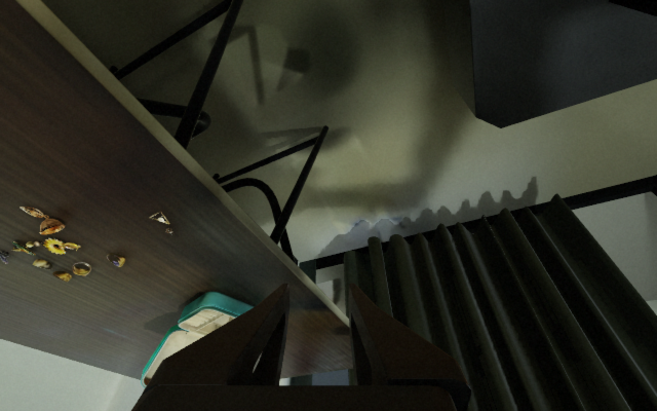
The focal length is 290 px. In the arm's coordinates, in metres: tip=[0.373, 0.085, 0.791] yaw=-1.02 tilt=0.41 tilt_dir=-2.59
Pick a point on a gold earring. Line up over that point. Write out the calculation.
Gold earring: pixel (53, 227)
Where the gripper would land: above the picture
Offset right in the picture ~ -0.295 m
Offset up in the picture ~ -0.104 m
Picture right, in the arm's axes = (cos(yaw), sin(yaw)) = (cos(-1.02), sin(-1.02)) = (0.523, -0.852)
Picture up, in the arm's axes = (-sin(yaw), cos(yaw)) = (0.852, 0.523)
Move = offset right * picture right + offset up * picture up = -0.295 * (0.523, -0.852) + (-0.104) * (0.852, 0.523) = (-0.243, 0.197) m
New position = tip + move = (0.373, 0.085) + (-0.243, 0.197) = (0.130, 0.282) m
Distance to move = sqrt((-0.243)**2 + 0.197**2) = 0.313 m
Lined up already (within 0.02 m)? 0.313 >= 0.02, so no
